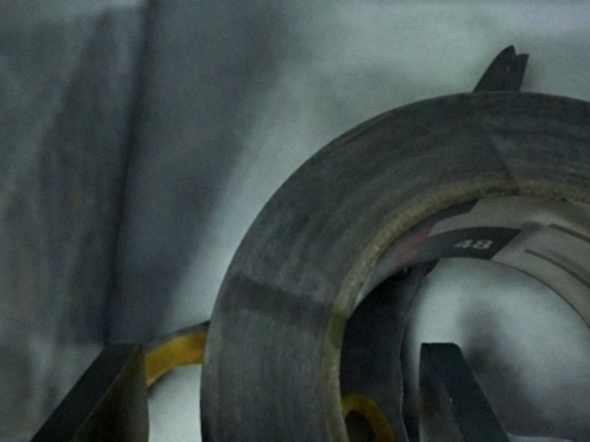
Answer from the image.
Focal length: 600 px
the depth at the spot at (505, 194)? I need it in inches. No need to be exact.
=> 5
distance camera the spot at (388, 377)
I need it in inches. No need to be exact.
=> 6
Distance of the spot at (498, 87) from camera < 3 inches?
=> no
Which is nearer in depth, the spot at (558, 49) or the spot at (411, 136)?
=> spot at (411, 136)
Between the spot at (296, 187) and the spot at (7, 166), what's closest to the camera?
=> spot at (296, 187)
